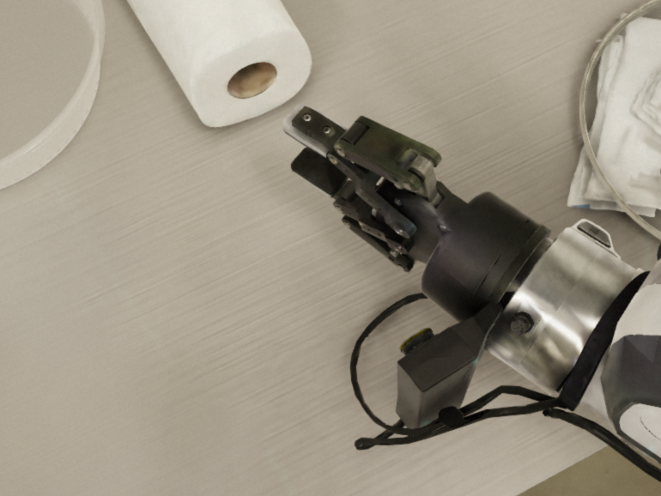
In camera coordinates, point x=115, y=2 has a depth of 0.742 m.
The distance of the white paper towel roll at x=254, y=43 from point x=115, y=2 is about 0.202 m.
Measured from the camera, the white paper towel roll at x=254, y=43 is 0.608 m away.
